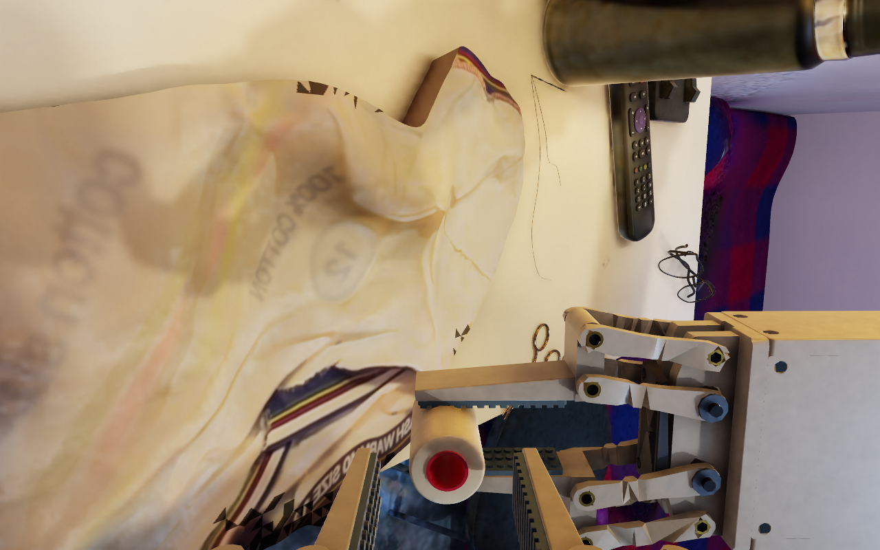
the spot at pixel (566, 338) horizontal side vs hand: right
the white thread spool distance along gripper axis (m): 0.01
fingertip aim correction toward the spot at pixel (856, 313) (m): 0.16 to the right and 0.04 up
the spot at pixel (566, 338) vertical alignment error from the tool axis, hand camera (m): 0.03 up
